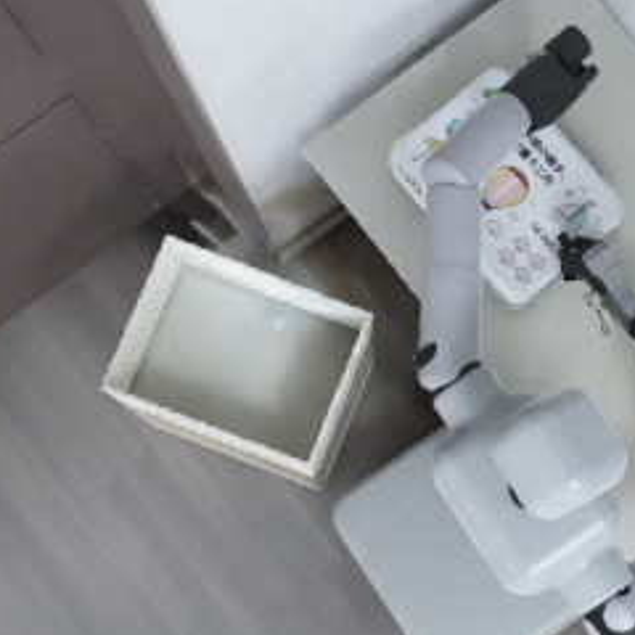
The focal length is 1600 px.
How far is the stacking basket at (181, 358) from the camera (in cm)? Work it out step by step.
Physical size ~ 41.4 cm
Opposite edges: (132, 313), (346, 396)
Size in pixels = sqrt((346 - 132)**2 + (396 - 313)**2) = 230 px
Depth = focal length * physical size / size in pixels = 1600 * 41.4 / 230 = 288.0 cm
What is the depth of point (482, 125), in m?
2.389
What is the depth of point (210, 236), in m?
3.597
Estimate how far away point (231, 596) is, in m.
3.478
